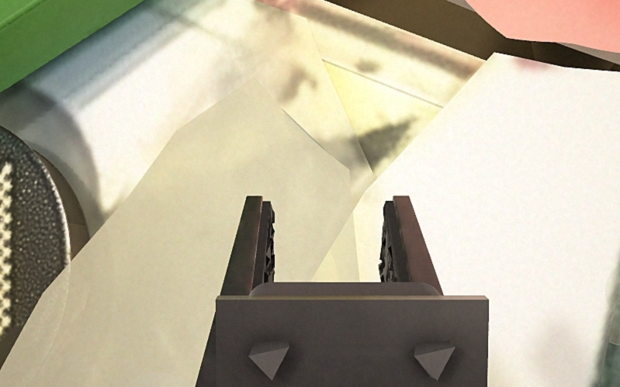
How much greater is the camera distance to point column 254, row 5 than to point column 391, row 317?
(1) 54 cm
(2) 28 cm
(3) 14 cm
(4) 104 cm
(2) 28 cm
Depth to point column 183, row 10, please.
(1) 24 cm
(2) 36 cm
(2) 36 cm
How far are point column 391, row 317 and point column 183, row 10 from each other?
(1) 61 cm
(2) 16 cm
(3) 120 cm
(4) 31 cm
(4) 31 cm
Is the camera more than 70 cm away from point column 208, row 75?
(1) Yes
(2) No
(2) No
